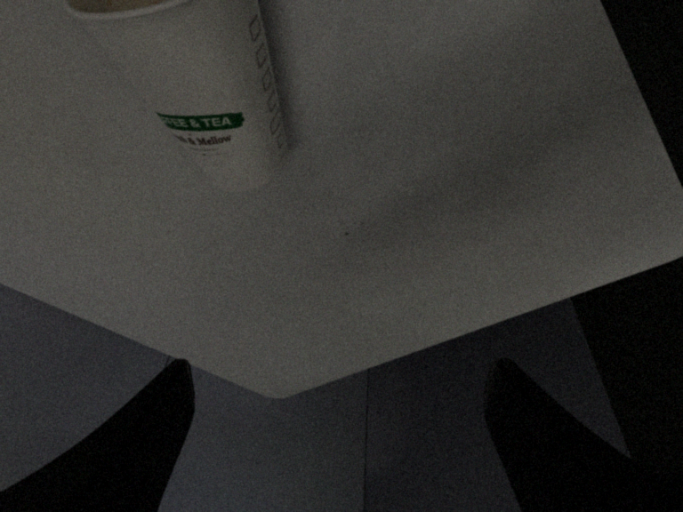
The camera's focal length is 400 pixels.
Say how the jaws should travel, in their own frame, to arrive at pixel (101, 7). Move 12.2 centimetres left, 12.1 centimetres up and 13.1 centimetres forward.
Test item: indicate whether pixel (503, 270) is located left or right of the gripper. Right.
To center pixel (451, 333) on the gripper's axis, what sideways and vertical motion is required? To center pixel (451, 333) on the tool axis, the gripper moves 13.0 centimetres right and 19.8 centimetres down.
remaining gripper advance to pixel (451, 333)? Something like 27.4 centimetres.
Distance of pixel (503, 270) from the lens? Looks like 38.1 centimetres.
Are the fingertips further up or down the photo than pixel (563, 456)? The fingertips are further up in the photo.
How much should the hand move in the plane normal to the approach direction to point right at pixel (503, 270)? In the end effector's frame, pointing the fingers straight at pixel (503, 270) calls for a shift of 15.5 centimetres right and 8.7 centimetres down.
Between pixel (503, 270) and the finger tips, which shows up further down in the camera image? The finger tips are further down in the camera image.
